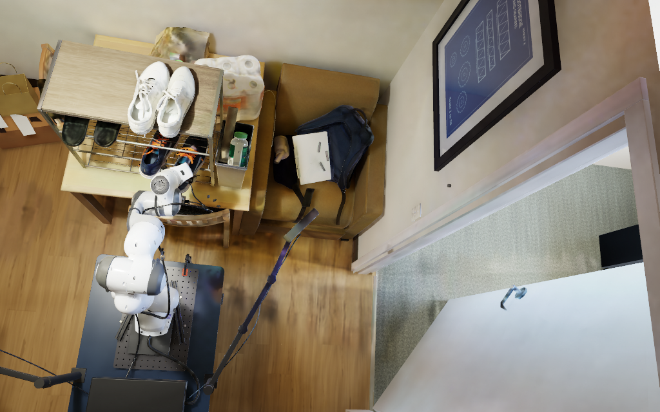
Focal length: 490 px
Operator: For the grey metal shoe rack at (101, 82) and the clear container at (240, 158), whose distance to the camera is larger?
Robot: the clear container
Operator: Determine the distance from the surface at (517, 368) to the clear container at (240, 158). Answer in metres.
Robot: about 1.5 metres
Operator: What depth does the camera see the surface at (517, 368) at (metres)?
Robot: about 2.0 metres
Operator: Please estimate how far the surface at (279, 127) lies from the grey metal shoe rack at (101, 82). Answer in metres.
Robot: about 1.2 metres
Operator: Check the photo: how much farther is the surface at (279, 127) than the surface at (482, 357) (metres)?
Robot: about 0.5 metres
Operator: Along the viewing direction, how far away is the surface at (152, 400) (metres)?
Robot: about 2.0 metres
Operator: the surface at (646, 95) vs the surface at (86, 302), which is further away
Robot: the surface at (86, 302)
